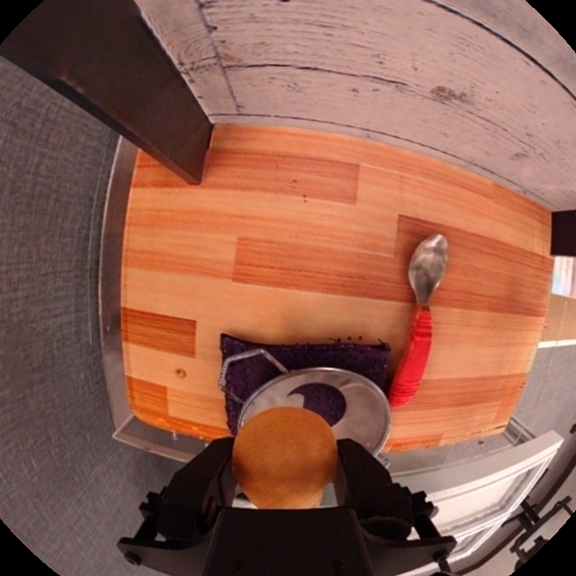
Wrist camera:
Which is the closer of the two, the spoon near (x=426, y=262) or the chicken near (x=306, y=458)?
chicken
Report the depth value at point (x=210, y=142). Give it in centimeters. Leave out the unit.
15.0
How far back is point (x=266, y=319) relative to point (x=184, y=143), as seen by the camera, in centimeters? Leave out the unit.
5.1
Estimate the camera's range to point (x=114, y=476). Give it in centimeters. Leave out the unit.
21.0
distance from camera to the silver metal container near (x=360, y=426), in centimeters? Leave out the unit.
15.7
